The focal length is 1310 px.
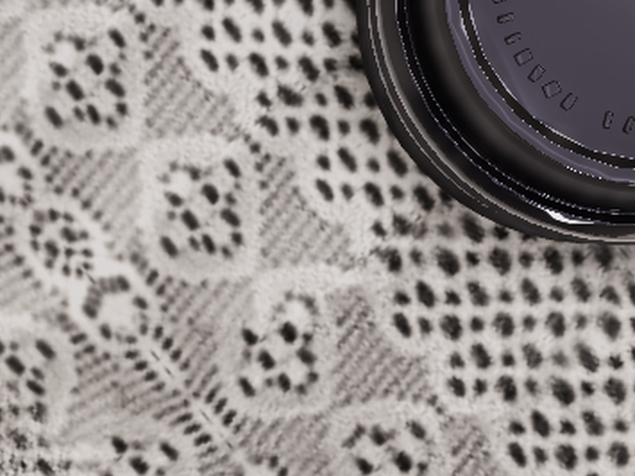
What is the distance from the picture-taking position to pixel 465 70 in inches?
7.98

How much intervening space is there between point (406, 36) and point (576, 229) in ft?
0.13

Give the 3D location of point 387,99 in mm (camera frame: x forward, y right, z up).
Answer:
(224, 12, 23)

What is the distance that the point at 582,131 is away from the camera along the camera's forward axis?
0.674 feet

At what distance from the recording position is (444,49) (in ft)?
0.67

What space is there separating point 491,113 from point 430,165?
24 mm

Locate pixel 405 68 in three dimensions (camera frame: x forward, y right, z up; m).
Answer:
(0.212, 0.014, 0.027)

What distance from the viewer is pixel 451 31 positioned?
0.665 ft

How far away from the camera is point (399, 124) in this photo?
0.737ft

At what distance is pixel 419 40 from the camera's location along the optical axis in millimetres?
212

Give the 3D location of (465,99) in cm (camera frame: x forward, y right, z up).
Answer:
(20.5, 2.3, 2.1)

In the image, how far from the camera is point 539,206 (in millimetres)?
213

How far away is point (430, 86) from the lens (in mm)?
213

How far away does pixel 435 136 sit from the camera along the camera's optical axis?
0.698ft

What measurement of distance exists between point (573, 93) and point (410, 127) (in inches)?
1.08
